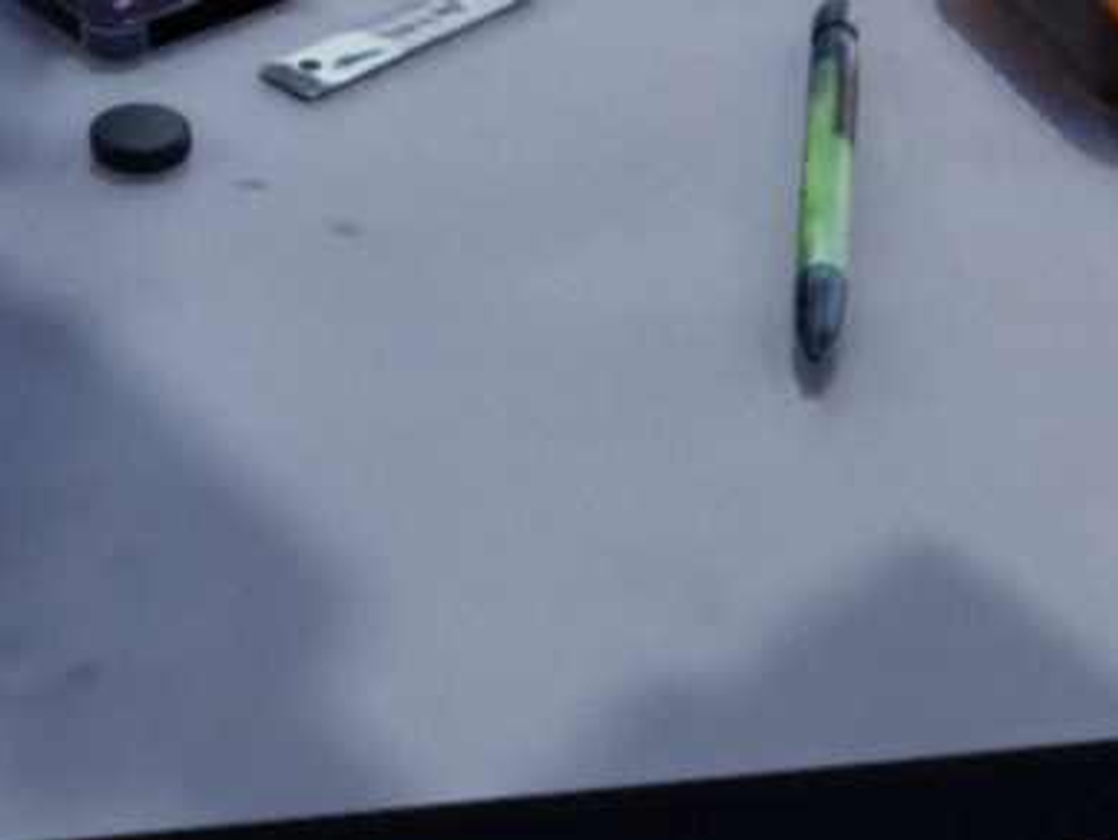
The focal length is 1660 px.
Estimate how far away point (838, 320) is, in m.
0.336
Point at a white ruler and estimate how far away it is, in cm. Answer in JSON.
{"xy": [398, 33], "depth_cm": 43.6}
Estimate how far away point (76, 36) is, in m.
0.424
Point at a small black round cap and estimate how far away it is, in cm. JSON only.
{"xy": [137, 134], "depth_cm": 38.1}
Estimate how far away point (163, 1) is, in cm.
42.6
